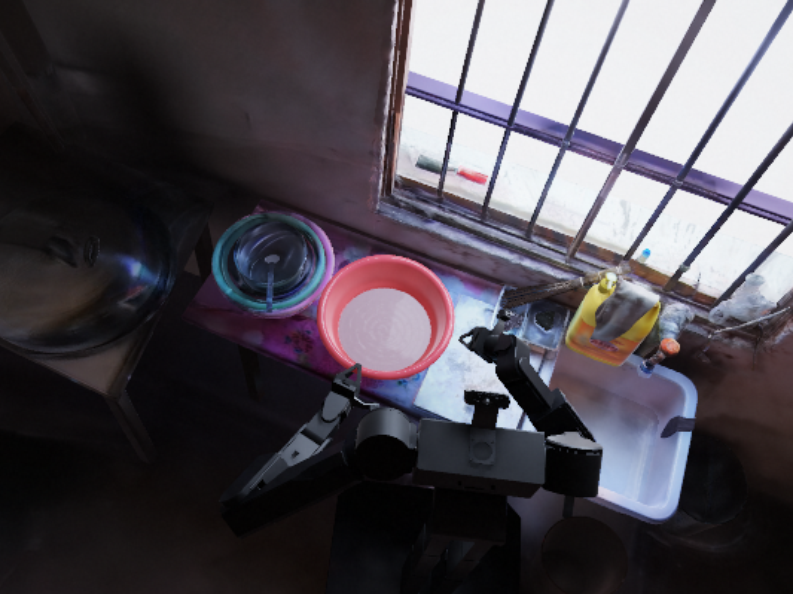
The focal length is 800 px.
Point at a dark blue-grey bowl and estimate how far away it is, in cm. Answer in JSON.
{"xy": [292, 262], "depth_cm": 238.9}
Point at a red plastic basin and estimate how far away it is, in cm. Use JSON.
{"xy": [384, 292], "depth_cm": 231.3}
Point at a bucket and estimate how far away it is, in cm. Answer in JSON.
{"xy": [570, 547], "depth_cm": 276.8}
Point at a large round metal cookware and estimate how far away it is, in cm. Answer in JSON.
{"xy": [60, 250], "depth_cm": 230.3}
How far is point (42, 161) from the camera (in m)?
2.624
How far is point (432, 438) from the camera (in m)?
1.650
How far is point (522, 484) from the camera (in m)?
1.632
